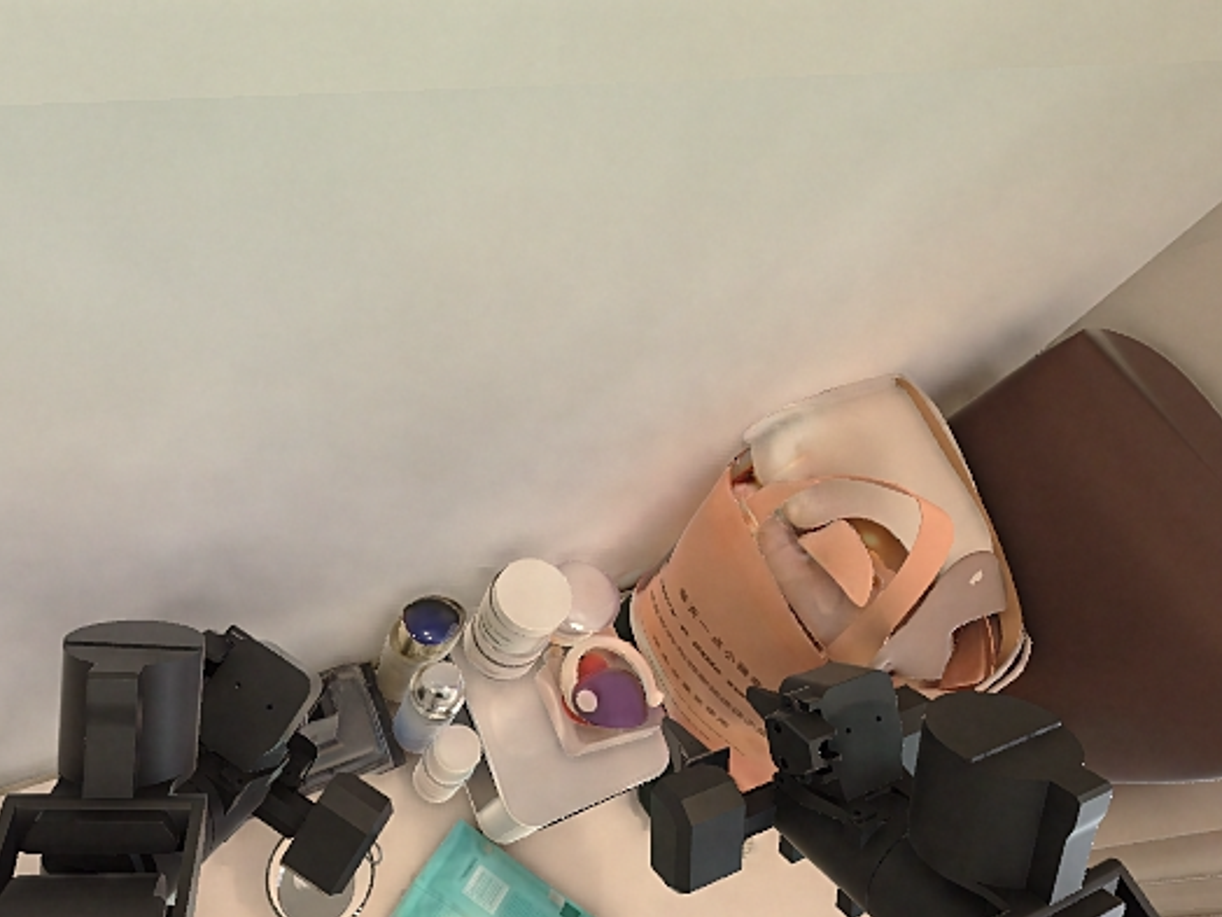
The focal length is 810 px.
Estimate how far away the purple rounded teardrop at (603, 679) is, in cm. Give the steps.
True span ≈ 8.1 cm
Edge pixels: (568, 653), (647, 713)
Span in pixels = √((647 − 568)² + (713 − 653)²) = 99 px
Distance = focal length × true span / span in pixels = 810 × 8.1 / 99 = 66.3 cm
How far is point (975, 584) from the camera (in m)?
0.581
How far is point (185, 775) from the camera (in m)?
0.356
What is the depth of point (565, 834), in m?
0.742
